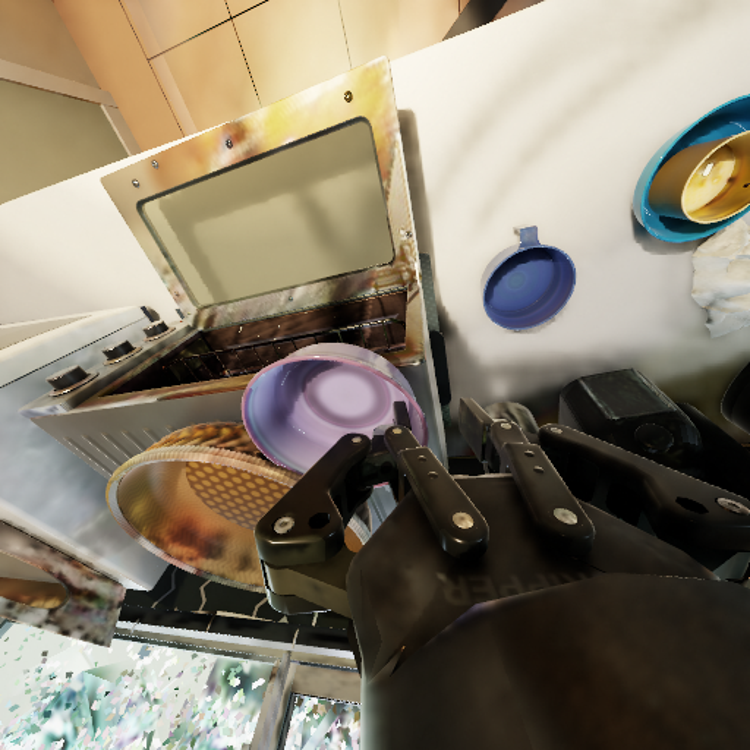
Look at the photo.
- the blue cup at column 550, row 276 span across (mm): 112
